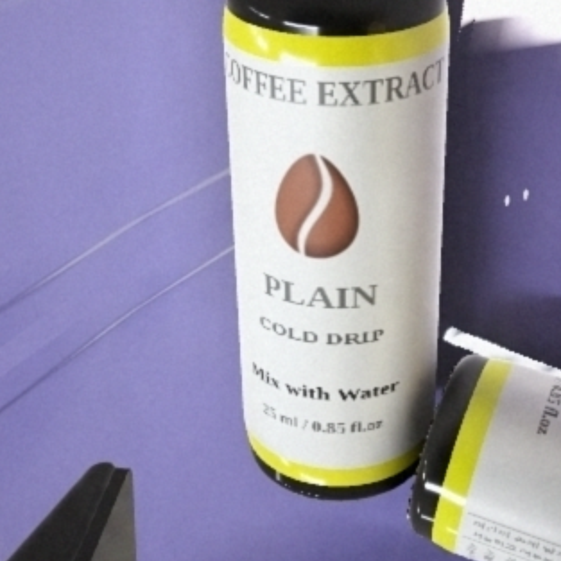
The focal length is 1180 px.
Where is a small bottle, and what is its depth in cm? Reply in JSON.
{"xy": [357, 81], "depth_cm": 11.5}
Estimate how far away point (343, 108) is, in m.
0.116
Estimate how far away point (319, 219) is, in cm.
12.2
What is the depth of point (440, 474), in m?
0.132
